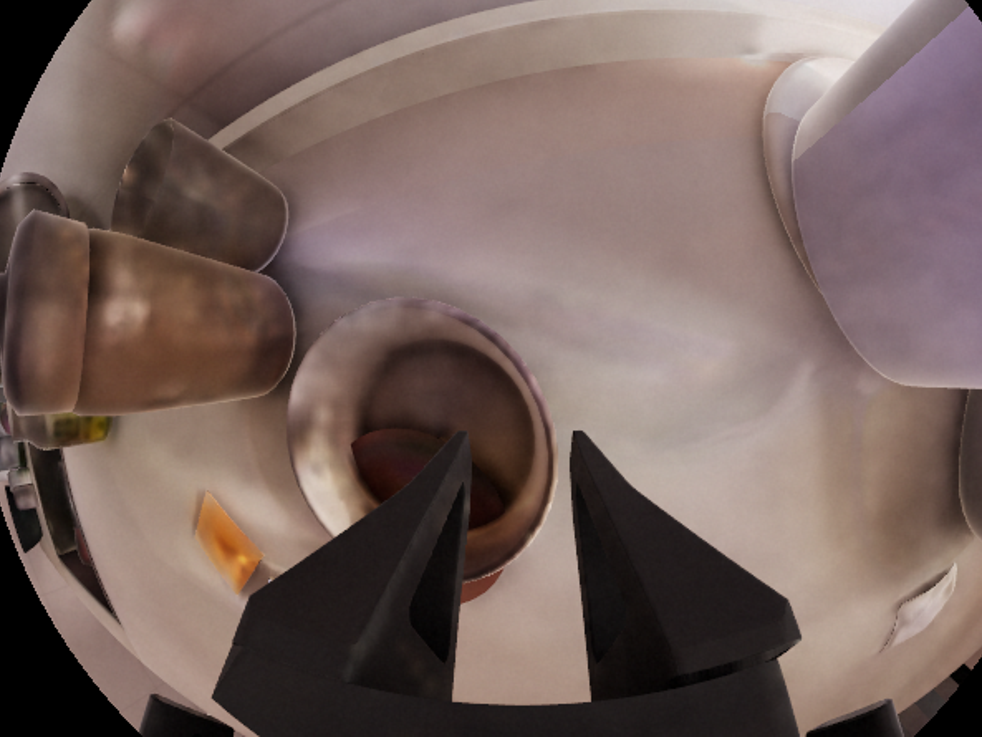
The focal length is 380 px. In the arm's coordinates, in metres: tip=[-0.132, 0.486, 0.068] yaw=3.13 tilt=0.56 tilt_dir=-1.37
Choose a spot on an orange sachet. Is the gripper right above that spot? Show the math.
Orange sachet: pixel (214, 524)
Going straight down, the gripper lands at: (535, 422)
Error right in the image ~ -0.229 m
Error up in the image ~ -0.095 m
Image right, in the arm's axes = (cos(yaw), sin(yaw)) = (cos(3.13), sin(3.13)) = (-1.000, 0.012)
Image up, in the arm's axes = (-sin(yaw), cos(yaw)) = (-0.012, -1.000)
Move = error right * image right + error up * image up = -0.229 * (-1.000, 0.012) + (-0.095) * (-0.012, -1.000) = (0.230, 0.092) m
Target = tip + move = (-0.132, 0.486) + (0.230, 0.092) = (0.098, 0.578) m
Distance to move = sqrt(0.230**2 + 0.092**2) = 0.248 m
Lined up (within 0.02 m)? 0.248 >= 0.02, so no
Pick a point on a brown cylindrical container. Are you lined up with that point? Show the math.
Brown cylindrical container: pixel (206, 317)
Going straight down, the gripper lands at: (535, 422)
Error right in the image ~ -0.126 m
Error up in the image ~ 0.042 m
Image right, in the arm's axes = (cos(yaw), sin(yaw)) = (cos(3.13), sin(3.13)) = (-1.000, 0.012)
Image up, in the arm's axes = (-sin(yaw), cos(yaw)) = (-0.012, -1.000)
Move = error right * image right + error up * image up = -0.126 * (-1.000, 0.012) + 0.042 * (-0.012, -1.000) = (0.125, -0.044) m
Target = tip + move = (-0.132, 0.486) + (0.125, -0.044) = (-0.007, 0.442) m
Distance to move = sqrt(0.125**2 + (-0.044)**2) = 0.133 m
Lined up (within 0.02 m)? 0.133 >= 0.02, so no
